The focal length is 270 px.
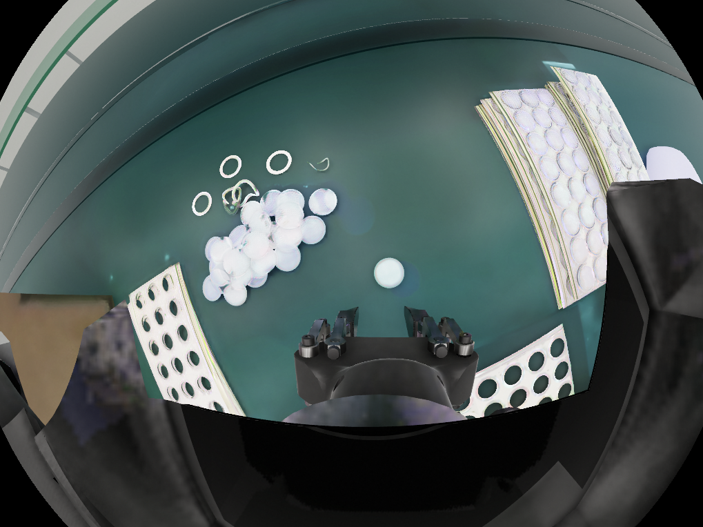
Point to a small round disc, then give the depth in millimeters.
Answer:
[389, 270], 276 millimeters

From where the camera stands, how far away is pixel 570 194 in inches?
9.57

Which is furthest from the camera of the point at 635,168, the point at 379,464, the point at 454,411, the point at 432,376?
the point at 635,168

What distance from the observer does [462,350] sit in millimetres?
116

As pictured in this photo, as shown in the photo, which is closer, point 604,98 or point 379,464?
point 379,464

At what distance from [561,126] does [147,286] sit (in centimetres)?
62.4

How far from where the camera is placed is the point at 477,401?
25.4 centimetres

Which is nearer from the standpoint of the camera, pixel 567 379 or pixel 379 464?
pixel 379 464

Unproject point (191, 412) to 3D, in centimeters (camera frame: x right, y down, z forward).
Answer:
(-1.2, 1.1, 1.5)

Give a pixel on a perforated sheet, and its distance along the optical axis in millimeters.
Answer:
(234, 403), 279 millimeters

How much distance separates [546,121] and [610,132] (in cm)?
11.6

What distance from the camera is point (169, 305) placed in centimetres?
29.5

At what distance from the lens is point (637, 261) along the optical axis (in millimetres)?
12

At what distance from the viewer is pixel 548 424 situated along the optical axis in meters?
0.013

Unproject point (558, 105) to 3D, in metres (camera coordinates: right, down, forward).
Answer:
(0.301, -0.230, 0.257)

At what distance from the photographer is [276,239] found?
0.285 meters

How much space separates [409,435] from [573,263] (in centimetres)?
34.6

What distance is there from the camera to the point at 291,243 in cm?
28.3
